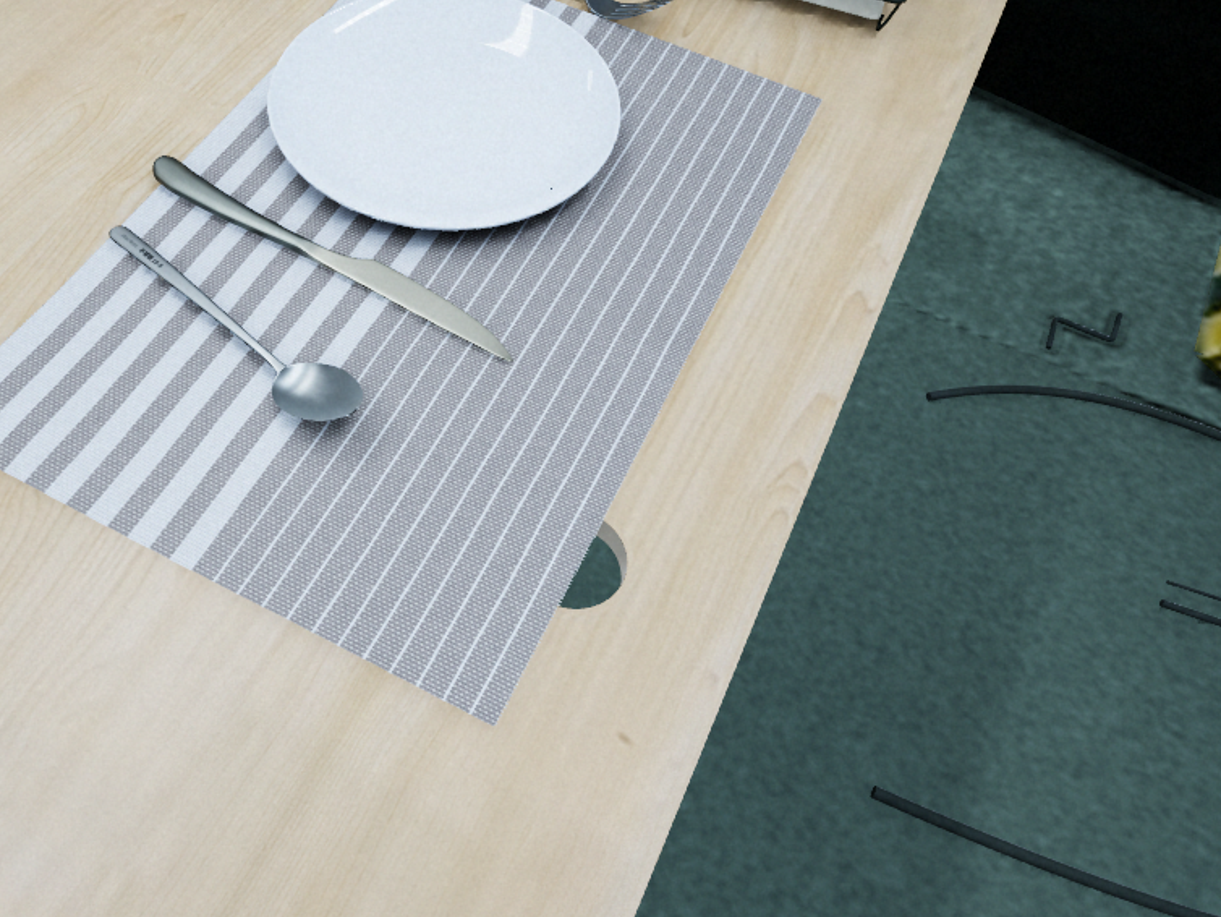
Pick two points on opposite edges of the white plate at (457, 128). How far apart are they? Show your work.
Real size: about 20.2 cm
Edges: (267, 108), (620, 108)
Size in pixels = 620 - 267 = 353 px
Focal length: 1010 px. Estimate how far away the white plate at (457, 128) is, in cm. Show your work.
Depth = focal length * real size / size in pixels = 1010 * 20.2 / 353 = 57.8 cm
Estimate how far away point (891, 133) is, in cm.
61.7
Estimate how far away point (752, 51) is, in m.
0.648
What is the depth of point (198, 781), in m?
0.408
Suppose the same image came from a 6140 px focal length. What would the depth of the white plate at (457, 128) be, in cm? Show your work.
Depth = focal length * real size / size in pixels = 6140 * 20.2 / 353 = 351.4 cm
